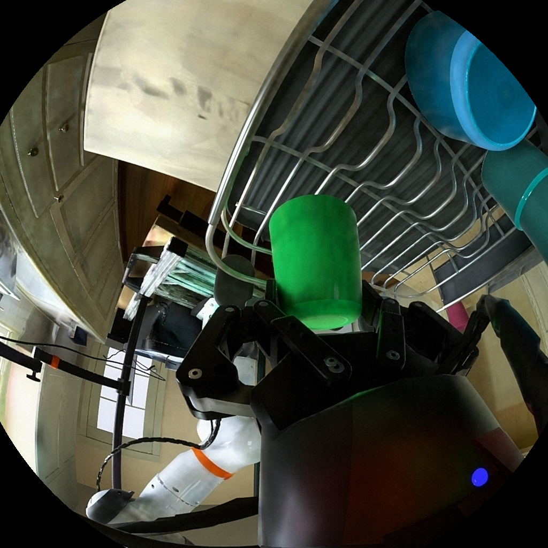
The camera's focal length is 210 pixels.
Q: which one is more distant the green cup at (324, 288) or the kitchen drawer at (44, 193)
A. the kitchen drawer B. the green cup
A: A
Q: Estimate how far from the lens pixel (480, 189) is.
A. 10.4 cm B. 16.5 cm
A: B
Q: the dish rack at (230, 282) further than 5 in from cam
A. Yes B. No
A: A
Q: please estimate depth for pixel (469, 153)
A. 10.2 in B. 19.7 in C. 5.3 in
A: C
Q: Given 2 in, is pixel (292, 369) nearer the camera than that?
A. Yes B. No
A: B
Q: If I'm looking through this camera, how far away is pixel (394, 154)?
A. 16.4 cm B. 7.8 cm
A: A
